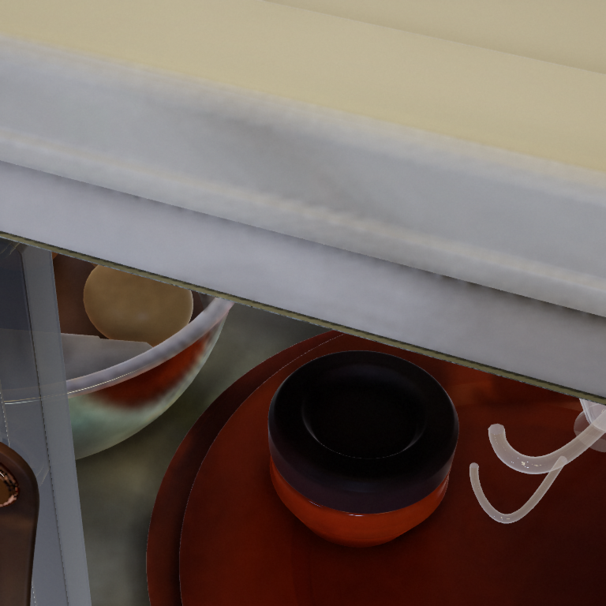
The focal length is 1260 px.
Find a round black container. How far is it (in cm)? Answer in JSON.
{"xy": [323, 449], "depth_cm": 42.3}
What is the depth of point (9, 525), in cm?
25.6
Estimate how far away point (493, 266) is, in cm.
17.0
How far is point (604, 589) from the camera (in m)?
0.443
